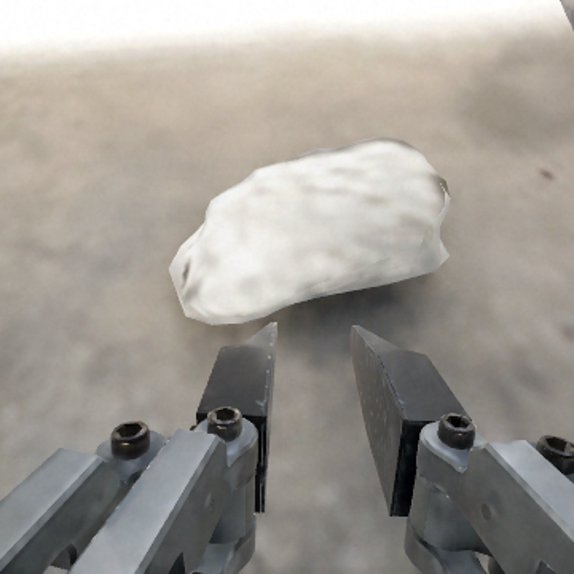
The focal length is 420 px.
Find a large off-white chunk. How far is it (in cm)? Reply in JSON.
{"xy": [391, 228], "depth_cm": 20.6}
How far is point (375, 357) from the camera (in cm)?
9.4
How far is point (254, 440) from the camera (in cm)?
6.2
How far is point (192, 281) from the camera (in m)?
0.217
